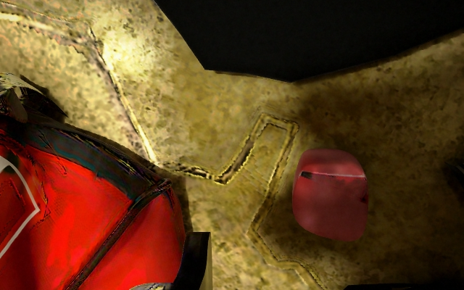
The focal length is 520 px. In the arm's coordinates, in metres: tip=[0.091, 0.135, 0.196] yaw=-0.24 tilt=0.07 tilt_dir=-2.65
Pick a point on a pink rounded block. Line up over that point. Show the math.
Pink rounded block: at (341, 209)
Where the gripper would land: (317, 115)
Error right in the image ≈ 0.013 m
Error up in the image ≈ -0.043 m
Image right, in the arm's axes = (cos(yaw), sin(yaw)) = (cos(-0.24), sin(-0.24)) = (0.971, -0.238)
Image up, in the arm's axes = (-sin(yaw), cos(yaw)) = (0.238, 0.971)
Move = error right × image right + error up × image up = 0.013 × (0.971, -0.238) + (-0.043) × (0.238, 0.971) = (0.002, -0.045) m
Goal = tip + move = (0.091, 0.135) + (0.002, -0.045) = (0.093, 0.090) m
Length of the move = √(0.002² + (-0.045)²) = 0.045 m
Lined up already (within 0.02 m)? 0.045 ≥ 0.02, so no
